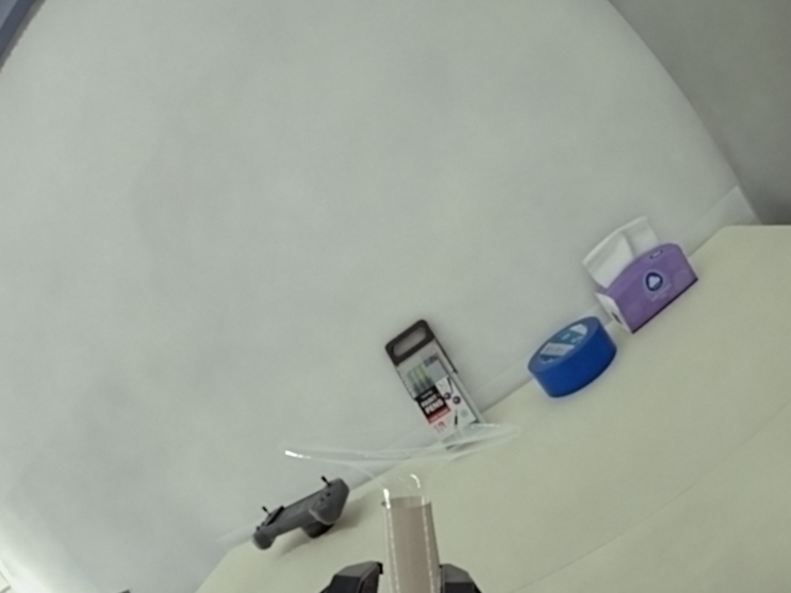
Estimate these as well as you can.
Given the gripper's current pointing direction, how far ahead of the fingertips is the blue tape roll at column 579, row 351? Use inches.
15.5in
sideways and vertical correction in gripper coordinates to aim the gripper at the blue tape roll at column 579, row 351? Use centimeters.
Right: 18.0cm; up: 3.0cm
